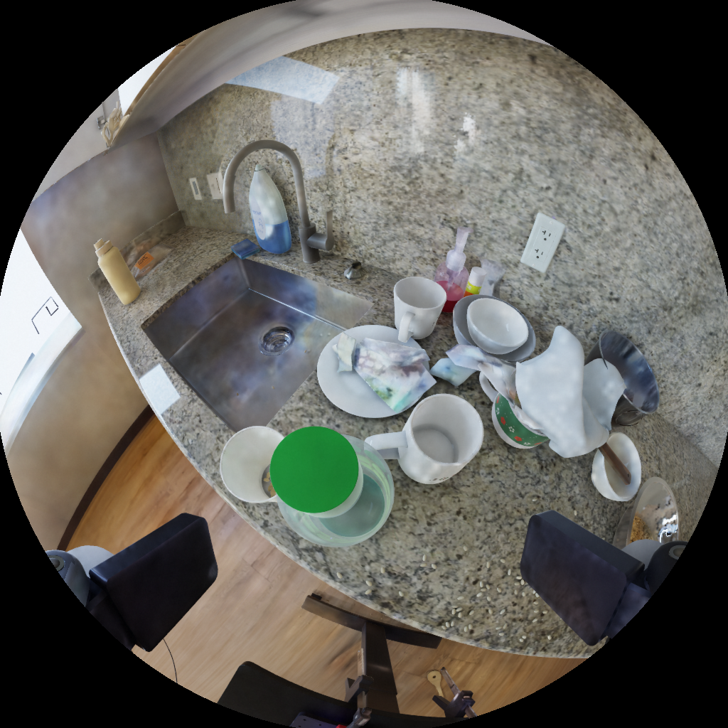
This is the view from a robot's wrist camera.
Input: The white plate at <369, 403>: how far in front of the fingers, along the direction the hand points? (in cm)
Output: about 33.0 centimetres
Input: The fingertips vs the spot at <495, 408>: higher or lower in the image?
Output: lower
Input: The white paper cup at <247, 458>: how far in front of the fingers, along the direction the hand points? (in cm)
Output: about 23.3 centimetres
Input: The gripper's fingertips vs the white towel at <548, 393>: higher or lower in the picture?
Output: lower
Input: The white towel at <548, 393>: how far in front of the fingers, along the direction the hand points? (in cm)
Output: about 18.5 centimetres
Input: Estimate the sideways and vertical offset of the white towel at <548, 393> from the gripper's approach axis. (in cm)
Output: 22.3 centimetres to the right and 4.4 centimetres up
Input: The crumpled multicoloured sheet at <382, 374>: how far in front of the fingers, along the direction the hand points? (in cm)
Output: about 33.8 centimetres
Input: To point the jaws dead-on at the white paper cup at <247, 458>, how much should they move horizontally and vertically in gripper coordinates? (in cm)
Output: 15.1 centimetres to the left and 3.5 centimetres down
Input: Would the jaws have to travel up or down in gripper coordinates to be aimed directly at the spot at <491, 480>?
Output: down
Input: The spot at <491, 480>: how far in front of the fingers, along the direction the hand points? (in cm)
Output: about 27.3 centimetres
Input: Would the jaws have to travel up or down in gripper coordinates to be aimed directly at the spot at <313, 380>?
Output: up
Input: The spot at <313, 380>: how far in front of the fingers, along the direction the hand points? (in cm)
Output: about 36.0 centimetres
